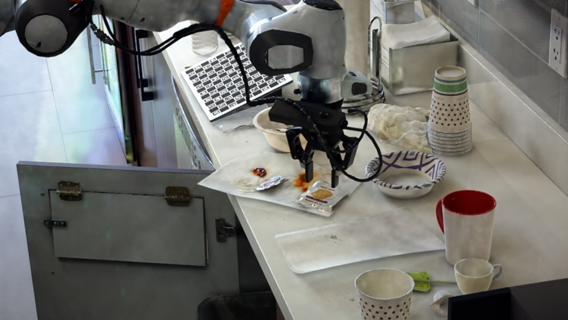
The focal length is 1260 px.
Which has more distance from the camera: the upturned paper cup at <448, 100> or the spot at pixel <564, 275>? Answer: The upturned paper cup at <448, 100>.
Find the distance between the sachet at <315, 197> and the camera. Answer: 2.34 m.
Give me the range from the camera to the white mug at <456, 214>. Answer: 2.06 m.
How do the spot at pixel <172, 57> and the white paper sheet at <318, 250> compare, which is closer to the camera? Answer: The white paper sheet at <318, 250>.
